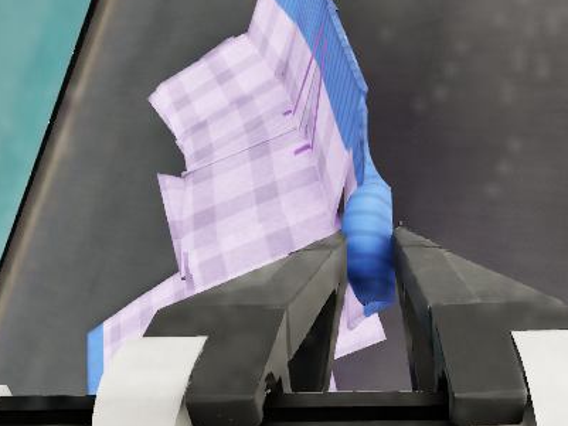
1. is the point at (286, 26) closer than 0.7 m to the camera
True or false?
True.
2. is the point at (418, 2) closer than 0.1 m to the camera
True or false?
False.
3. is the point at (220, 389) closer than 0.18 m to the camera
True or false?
True.
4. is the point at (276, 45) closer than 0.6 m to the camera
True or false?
True.
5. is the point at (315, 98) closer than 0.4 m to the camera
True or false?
True.
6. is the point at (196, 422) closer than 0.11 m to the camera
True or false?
True.
